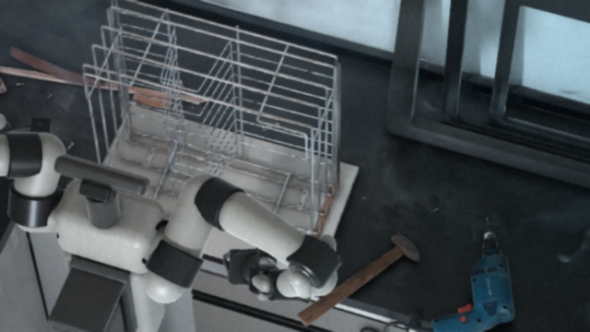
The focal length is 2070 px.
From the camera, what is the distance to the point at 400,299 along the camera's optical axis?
14.287 feet

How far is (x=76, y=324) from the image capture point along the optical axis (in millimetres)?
3920

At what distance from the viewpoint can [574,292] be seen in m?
4.359

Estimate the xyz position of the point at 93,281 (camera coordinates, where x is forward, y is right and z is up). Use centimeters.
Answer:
(396.8, -38.6, -22.2)

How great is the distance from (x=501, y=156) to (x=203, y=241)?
0.884 m

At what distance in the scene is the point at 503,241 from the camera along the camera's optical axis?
14.523ft

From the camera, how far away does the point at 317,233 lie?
4412 millimetres

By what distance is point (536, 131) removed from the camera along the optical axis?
4.545 metres

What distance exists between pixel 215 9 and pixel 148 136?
1.185 feet

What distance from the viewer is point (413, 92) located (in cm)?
446.6

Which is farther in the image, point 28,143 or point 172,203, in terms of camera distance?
point 172,203

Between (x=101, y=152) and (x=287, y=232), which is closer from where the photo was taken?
(x=287, y=232)

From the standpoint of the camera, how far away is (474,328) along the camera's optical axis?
427.9 centimetres

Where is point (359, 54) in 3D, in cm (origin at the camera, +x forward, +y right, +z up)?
(465.7, 14.6, 25.0)

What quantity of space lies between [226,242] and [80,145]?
1.366ft

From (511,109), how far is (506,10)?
1.117 feet
